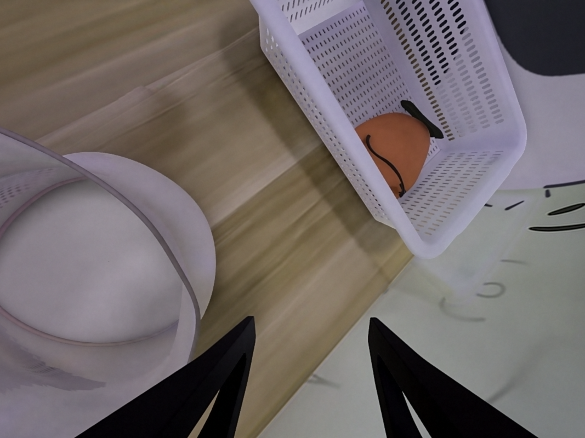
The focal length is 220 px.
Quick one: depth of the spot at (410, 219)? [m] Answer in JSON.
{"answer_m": 0.286}
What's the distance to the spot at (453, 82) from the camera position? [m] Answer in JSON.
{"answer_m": 0.297}
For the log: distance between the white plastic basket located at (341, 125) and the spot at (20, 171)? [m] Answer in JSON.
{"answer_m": 0.222}
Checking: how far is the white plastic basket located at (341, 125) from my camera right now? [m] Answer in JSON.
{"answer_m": 0.195}
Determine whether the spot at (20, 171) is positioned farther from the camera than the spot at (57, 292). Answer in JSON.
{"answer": false}
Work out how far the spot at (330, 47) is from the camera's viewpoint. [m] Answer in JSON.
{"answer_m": 0.299}
